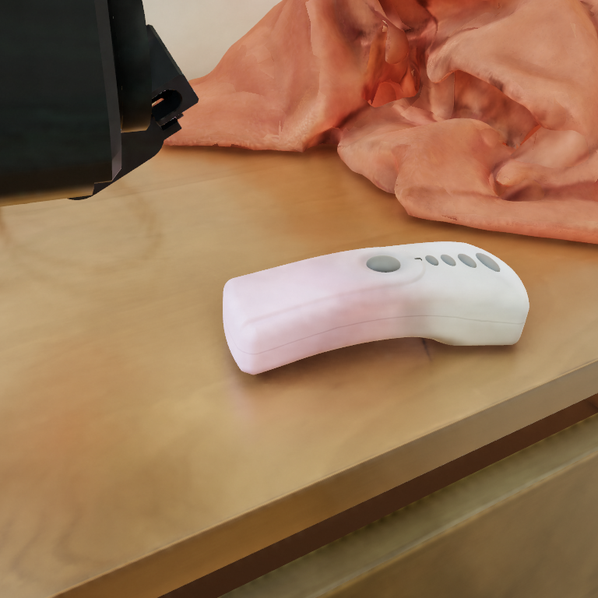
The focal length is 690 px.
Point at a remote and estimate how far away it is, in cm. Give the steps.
Position in the image: (311, 303)
Edge pixels: (223, 321), (524, 286)
Apparent size = √((524 - 223)² + (321 - 286)²) = 303 px
Physical size ≈ 13.1 cm
Distance from the camera = focal length · physical size / apparent size = 690 · 13.1 / 303 = 29.8 cm
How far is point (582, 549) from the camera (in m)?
0.36
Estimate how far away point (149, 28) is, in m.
0.25
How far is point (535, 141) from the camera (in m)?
0.42
